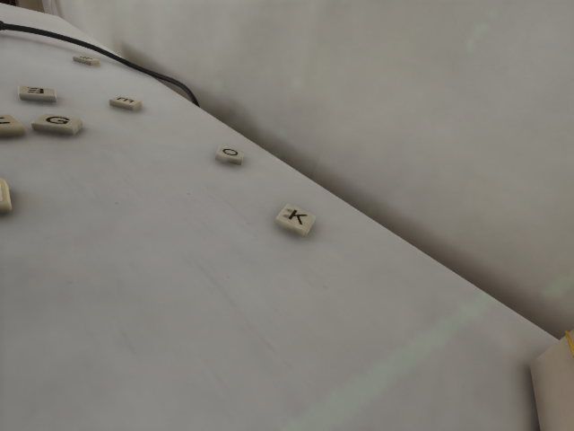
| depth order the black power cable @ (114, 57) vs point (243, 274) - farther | the black power cable @ (114, 57) |
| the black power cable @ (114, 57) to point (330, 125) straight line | 12.0 inches |
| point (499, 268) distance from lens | 6.8 inches |
